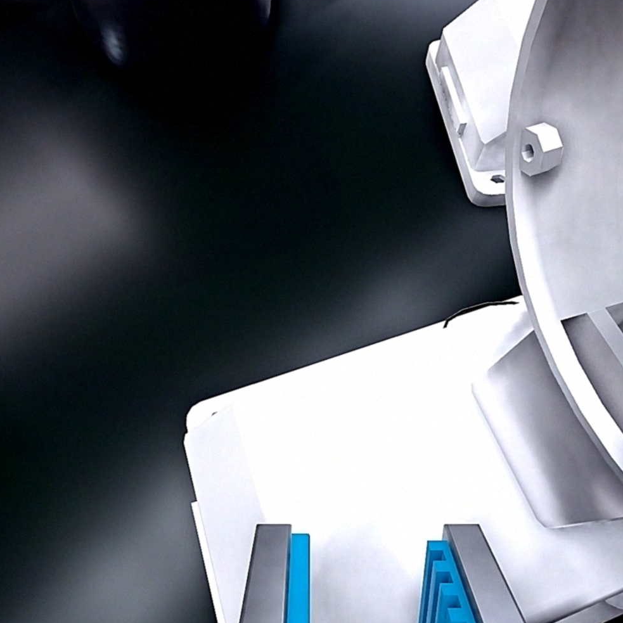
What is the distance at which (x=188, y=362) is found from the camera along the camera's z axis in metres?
0.171

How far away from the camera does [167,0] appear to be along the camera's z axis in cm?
20.5

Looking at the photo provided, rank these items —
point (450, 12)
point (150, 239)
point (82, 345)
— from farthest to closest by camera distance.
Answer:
point (450, 12), point (150, 239), point (82, 345)

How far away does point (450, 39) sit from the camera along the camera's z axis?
21.1 cm

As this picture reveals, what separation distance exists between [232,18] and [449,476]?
0.217 meters

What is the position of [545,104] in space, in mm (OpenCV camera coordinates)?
(33, -29, 66)

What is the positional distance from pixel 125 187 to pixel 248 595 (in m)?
0.183

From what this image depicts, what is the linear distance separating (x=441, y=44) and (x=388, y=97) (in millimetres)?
32

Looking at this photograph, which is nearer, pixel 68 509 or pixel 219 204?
pixel 68 509

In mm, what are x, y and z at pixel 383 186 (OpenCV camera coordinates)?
(31, -54, 206)

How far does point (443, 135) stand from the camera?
0.718 feet

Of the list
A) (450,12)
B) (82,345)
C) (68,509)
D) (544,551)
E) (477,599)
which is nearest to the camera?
(477,599)

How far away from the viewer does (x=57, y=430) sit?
16.1 cm

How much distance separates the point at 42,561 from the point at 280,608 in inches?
4.59

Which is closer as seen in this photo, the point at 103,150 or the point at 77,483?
the point at 77,483

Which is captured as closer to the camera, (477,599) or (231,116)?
(477,599)

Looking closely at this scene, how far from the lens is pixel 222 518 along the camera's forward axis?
121 millimetres

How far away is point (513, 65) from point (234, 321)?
0.146 meters

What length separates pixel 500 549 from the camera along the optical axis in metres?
0.108

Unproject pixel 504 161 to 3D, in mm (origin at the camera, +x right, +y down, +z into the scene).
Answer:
(79, -61, 194)

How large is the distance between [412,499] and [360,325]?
0.076 metres

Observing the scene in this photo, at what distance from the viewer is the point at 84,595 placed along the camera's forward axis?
140 millimetres

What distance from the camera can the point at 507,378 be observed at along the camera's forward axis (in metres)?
0.105
